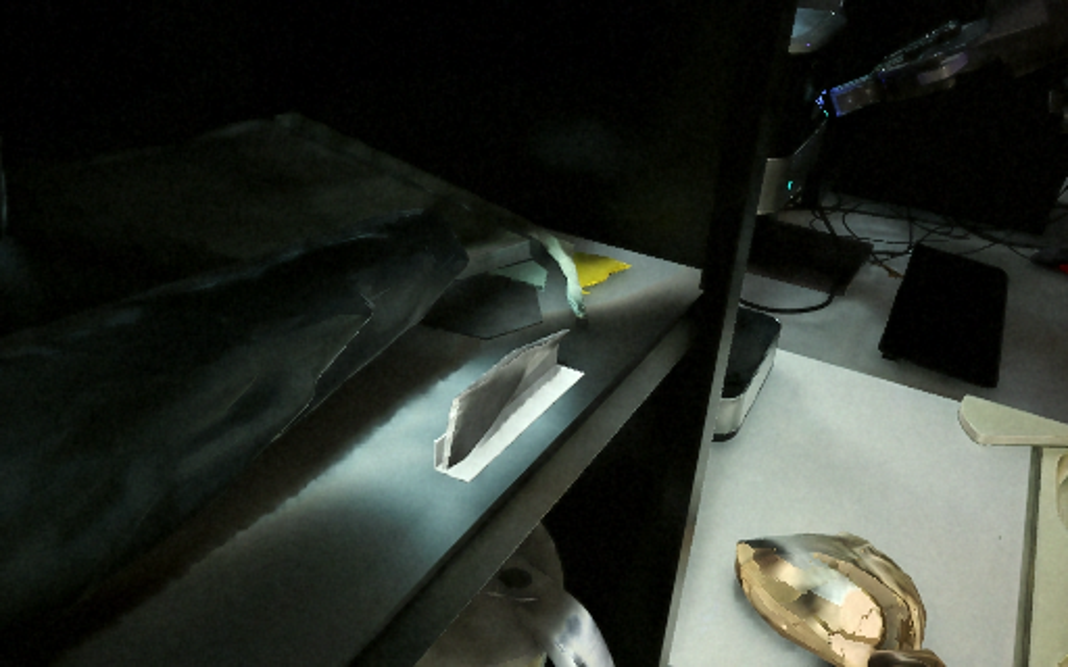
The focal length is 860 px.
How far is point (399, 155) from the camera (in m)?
0.492
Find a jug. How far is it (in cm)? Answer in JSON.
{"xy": [541, 618], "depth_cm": 44.3}
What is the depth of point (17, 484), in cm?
16.3
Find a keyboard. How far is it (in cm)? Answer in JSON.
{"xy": [960, 303], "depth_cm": 136.7}
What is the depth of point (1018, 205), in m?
1.722
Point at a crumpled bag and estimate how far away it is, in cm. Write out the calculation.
Pixel: (820, 576)
Endpoints: (749, 599), (921, 599)
Apparent size = 921 - 749 = 172 px
True size ≈ 11.9 cm
Depth = focal length * true size / apparent size = 860 * 11.9 / 172 = 59.5 cm
